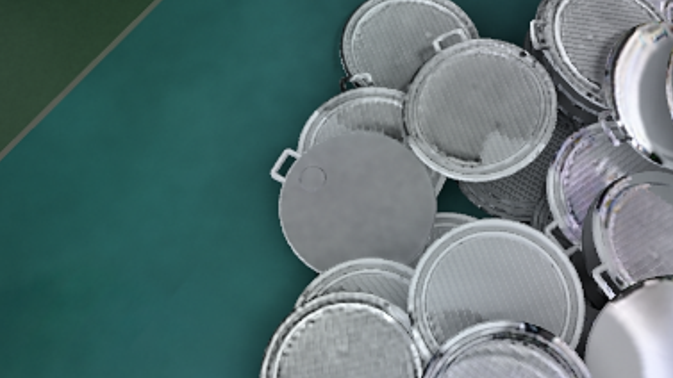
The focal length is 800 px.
Measure the straight-line distance from the surface at <348, 81> to the surface at <404, 304>.
A. 6.7 centimeters
B. 4.3 centimeters
C. 10.6 centimeters
Answer: A.
Depth reading at the surface at <520, 218>?
A. 21.7 centimeters
B. 70.6 centimeters
C. 39.2 centimeters
Answer: A.
Is it the surface at <404, 304> or the surface at <359, 43> that's closer to the camera?
A. the surface at <404, 304>
B. the surface at <359, 43>
Answer: A.
